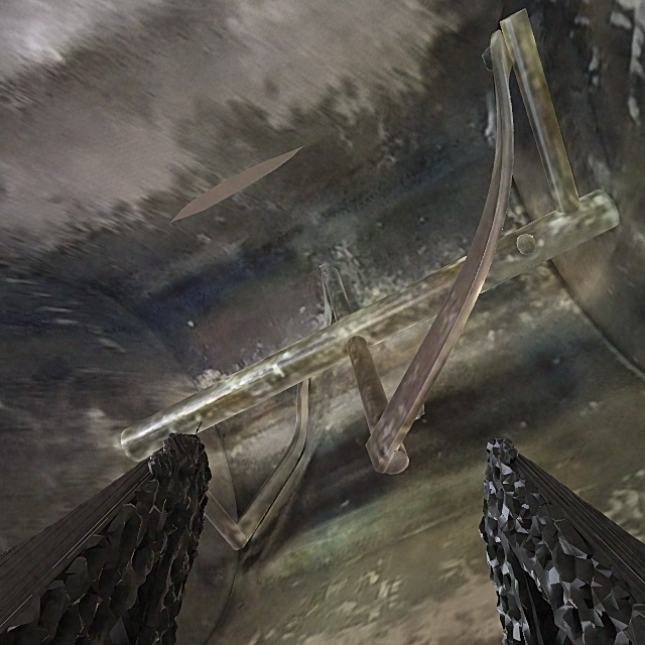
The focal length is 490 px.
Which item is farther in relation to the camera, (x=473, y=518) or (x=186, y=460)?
(x=473, y=518)

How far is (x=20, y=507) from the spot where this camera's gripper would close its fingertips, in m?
0.315

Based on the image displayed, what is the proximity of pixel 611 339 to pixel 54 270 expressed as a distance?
0.559 meters

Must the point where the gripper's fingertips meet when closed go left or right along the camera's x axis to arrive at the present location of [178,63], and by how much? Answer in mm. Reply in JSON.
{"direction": "left", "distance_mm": 92}

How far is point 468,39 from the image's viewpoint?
41.5cm

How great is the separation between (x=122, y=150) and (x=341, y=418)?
373 mm

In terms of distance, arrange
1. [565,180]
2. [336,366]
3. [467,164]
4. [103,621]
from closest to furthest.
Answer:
1. [103,621]
2. [565,180]
3. [467,164]
4. [336,366]

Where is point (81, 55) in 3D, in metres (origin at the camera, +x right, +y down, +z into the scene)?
(-0.131, -0.144, 0.265)

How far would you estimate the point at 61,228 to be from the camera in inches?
16.09

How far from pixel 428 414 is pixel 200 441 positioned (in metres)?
0.483

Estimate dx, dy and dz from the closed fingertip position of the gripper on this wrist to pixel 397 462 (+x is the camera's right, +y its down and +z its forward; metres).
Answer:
(0.038, 0.051, 0.179)

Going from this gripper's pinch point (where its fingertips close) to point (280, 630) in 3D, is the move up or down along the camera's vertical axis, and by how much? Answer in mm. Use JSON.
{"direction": "down", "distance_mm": 205}

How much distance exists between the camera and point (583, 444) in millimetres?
432

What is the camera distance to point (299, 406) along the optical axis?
56.5cm

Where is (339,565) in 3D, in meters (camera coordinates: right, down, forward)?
(0.015, 0.220, 0.442)

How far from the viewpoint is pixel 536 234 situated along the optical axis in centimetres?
38.3

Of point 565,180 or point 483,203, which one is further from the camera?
point 483,203

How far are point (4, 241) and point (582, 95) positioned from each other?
44.9 cm

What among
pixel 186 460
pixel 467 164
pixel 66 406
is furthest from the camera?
pixel 467 164

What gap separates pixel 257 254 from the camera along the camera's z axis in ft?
1.834

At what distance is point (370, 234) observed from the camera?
0.568 meters

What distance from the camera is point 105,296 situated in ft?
1.749

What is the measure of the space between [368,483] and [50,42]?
1.504ft

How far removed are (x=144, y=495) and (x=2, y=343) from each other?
36.7 centimetres

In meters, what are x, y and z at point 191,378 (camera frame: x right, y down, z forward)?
(-0.167, 0.072, 0.627)

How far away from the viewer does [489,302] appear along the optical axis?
1.879ft

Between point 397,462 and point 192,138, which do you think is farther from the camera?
point 192,138
